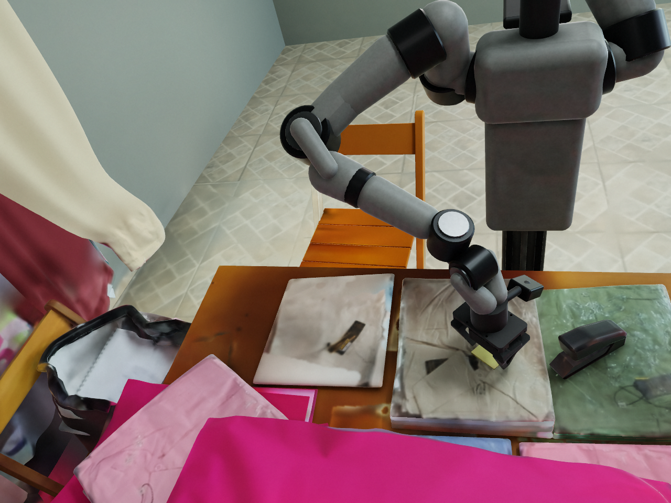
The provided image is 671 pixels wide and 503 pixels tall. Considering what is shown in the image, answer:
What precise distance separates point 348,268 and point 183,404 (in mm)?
464

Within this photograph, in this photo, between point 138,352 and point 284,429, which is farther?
point 138,352

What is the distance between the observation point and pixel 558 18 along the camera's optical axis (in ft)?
2.71

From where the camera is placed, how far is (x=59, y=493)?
3.017 feet

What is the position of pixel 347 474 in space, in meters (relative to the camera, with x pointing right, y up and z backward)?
(0.012, -0.222, -0.529)

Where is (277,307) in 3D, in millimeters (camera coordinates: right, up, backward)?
(-129, -123, -1176)

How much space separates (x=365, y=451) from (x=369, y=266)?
3.531 feet

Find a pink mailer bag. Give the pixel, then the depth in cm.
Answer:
(295,392), 100.7 cm

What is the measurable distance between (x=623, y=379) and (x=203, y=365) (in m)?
0.74

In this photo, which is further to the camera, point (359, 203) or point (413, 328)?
point (413, 328)

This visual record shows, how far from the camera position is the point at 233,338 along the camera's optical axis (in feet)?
3.74

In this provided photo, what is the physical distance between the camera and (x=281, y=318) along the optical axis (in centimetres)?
112.5

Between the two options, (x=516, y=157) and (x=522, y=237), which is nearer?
(x=516, y=157)

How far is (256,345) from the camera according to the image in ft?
3.65

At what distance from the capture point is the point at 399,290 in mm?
1139

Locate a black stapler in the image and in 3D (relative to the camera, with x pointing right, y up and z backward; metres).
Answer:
(603, 340), at (0.435, -0.144, -0.862)

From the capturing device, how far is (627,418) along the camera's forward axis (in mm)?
827

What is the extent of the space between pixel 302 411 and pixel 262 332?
0.729ft

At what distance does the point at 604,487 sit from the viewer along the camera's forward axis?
0.50 m
